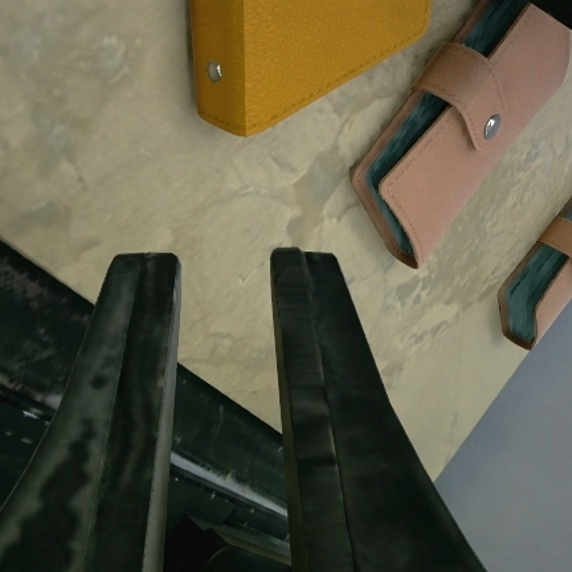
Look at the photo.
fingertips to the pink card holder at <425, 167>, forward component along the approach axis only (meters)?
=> roughly 0.174 m
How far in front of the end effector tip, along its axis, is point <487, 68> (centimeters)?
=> roughly 19.3 cm
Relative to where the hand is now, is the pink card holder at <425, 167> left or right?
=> right
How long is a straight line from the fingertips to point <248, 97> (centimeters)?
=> roughly 11.4 cm
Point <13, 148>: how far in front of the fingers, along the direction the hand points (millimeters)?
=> roughly 85 mm
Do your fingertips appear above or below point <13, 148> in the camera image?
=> below
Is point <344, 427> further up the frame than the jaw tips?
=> nope
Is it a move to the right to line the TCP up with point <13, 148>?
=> nope
